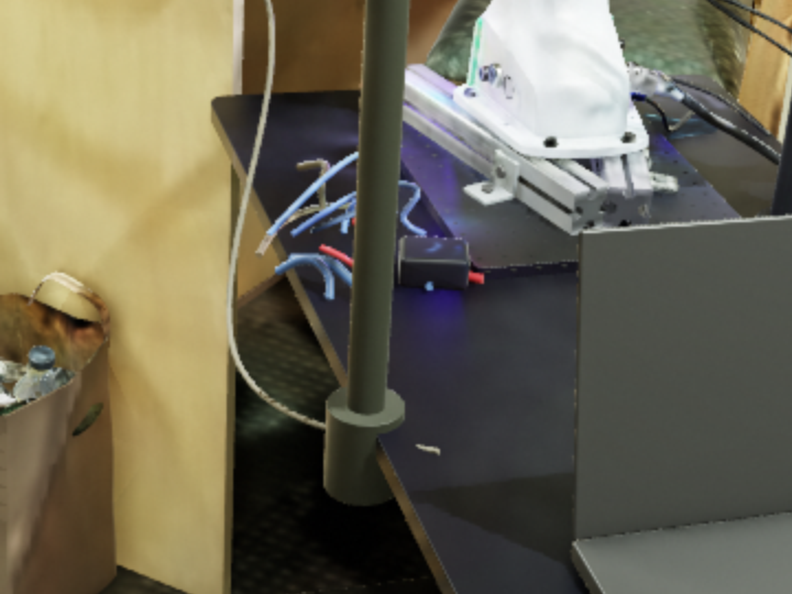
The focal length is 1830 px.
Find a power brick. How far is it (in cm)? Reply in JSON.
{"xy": [447, 262], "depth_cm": 164.9}
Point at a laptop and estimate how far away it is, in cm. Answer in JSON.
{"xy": [685, 364], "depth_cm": 131.2}
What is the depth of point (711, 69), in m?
2.521
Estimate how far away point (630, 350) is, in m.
1.293
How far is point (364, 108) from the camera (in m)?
1.327
